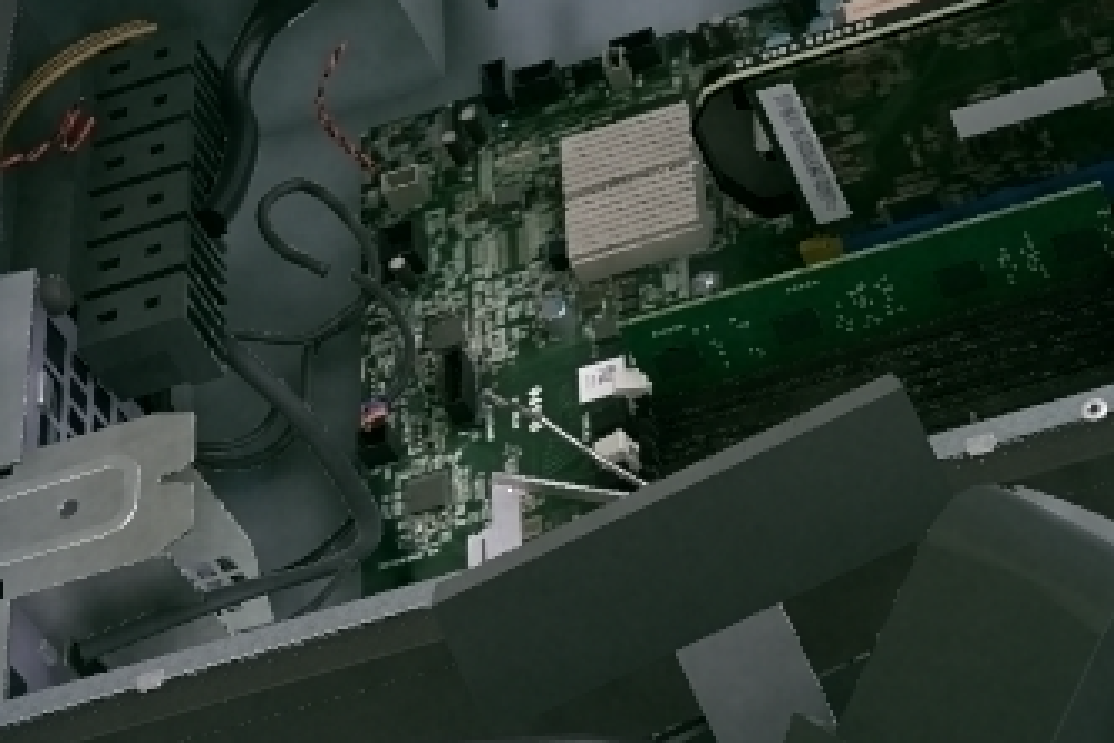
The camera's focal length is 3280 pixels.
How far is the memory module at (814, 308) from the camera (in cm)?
87.6
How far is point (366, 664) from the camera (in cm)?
68.3
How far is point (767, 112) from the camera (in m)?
0.87
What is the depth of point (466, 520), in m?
0.90
